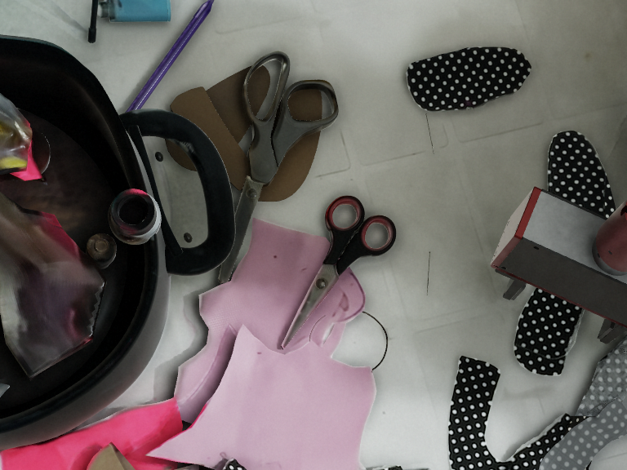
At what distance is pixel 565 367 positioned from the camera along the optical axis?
1.54m

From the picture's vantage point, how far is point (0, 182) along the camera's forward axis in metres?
1.46

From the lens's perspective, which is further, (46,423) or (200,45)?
(200,45)

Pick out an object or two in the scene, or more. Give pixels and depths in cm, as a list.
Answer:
- brown cardboard template (225, 89): 156.4 cm

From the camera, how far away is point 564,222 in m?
1.37

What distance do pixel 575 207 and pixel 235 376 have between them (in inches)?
12.07

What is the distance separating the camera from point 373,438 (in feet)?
4.93

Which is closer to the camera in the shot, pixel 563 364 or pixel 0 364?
pixel 0 364

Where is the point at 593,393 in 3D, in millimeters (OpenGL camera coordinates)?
(232, -131, -1525)

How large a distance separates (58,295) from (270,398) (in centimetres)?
19.6

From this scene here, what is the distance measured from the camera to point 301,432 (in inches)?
58.32

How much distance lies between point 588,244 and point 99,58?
456 mm

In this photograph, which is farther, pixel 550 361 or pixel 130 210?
pixel 550 361

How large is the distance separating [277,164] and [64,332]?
246 mm

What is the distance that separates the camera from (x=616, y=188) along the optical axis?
1.59m

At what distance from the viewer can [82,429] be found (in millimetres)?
1460

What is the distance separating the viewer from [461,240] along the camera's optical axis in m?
1.56

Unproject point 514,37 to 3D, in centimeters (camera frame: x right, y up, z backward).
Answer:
(17.6, 17.3, -161.6)
